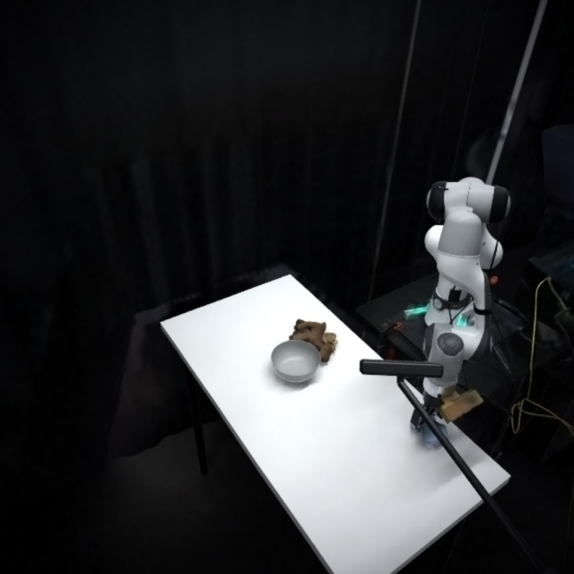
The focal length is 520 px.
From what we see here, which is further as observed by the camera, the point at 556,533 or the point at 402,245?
the point at 402,245

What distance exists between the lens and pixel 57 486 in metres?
2.497

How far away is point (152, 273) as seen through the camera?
2.143m

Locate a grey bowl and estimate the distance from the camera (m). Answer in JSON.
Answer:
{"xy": [293, 354], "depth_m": 1.857}

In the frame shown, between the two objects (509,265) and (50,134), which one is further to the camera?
(509,265)

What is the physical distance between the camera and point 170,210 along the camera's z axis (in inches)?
79.77

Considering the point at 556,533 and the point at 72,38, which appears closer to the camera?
the point at 72,38

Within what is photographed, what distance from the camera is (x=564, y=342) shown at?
6.317 feet

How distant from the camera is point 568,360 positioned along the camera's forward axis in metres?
1.878

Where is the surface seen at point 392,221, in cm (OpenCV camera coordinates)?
(55.6, -34.3, 274.7)

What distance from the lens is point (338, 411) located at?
5.506ft

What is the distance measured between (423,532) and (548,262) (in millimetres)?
1561

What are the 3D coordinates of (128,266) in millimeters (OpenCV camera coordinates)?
(-629, -80, 2069)

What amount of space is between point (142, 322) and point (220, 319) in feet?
1.434

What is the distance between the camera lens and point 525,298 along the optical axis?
2513 millimetres

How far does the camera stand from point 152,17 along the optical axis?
162.2cm

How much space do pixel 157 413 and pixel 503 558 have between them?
1724 mm

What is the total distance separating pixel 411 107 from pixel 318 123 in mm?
501
